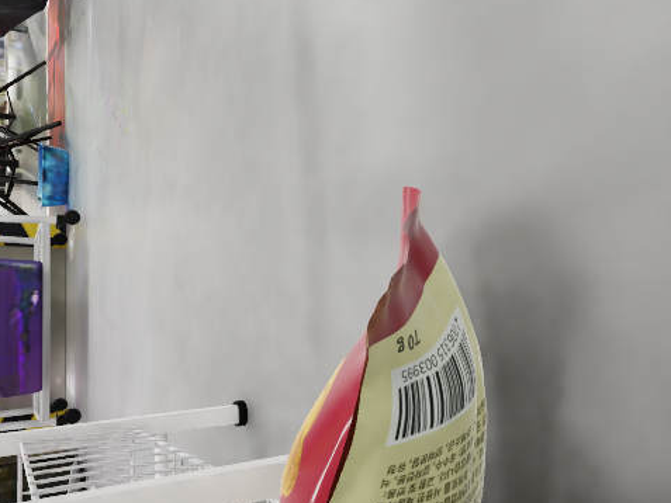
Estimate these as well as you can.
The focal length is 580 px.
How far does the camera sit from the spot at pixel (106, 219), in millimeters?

1197 millimeters

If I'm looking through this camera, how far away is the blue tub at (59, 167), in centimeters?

183 centimeters

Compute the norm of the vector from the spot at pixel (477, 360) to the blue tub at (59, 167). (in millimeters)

1887 millimeters

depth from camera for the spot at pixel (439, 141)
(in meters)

0.28 meters

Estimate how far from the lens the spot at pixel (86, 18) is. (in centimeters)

151 centimeters

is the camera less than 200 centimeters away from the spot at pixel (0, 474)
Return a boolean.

true

